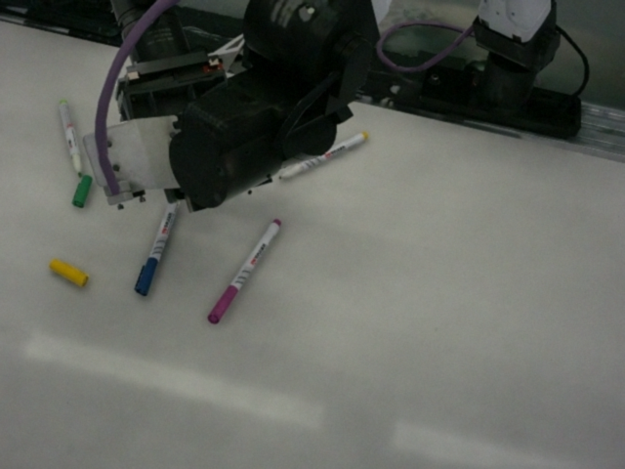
> What's the depth to the green pen cap seen at (84, 191)? (Unit: inches) Round it. Answer in a sentence.
I'd estimate 30 inches.
> Give me the depth of the blue pen cap seen at (147, 275). (Unit: inches) Round it. Answer in a sentence.
It's 27 inches away.
> Work out how far the purple pen cap seen at (220, 306) is from the camera's viewpoint. (Unit: inches) Round it. Answer in a sentence.
It's roughly 27 inches from the lens.
